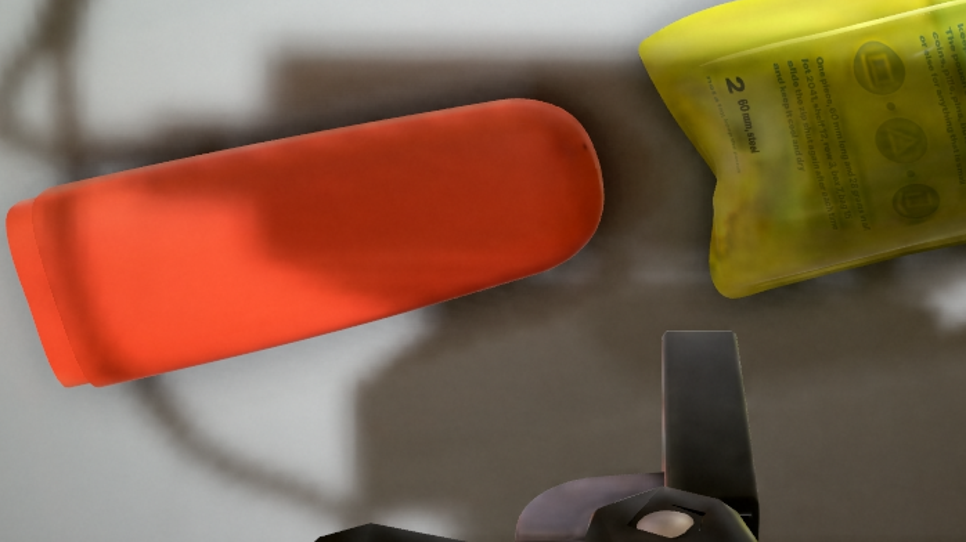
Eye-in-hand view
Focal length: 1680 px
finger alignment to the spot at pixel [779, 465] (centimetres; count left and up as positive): (+0.4, -9.6)
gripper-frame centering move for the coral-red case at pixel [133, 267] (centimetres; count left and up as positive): (+13.6, -4.4)
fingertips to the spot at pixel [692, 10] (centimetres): 18.1
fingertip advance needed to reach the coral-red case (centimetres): 16.3
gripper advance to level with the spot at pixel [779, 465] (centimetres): 17.9
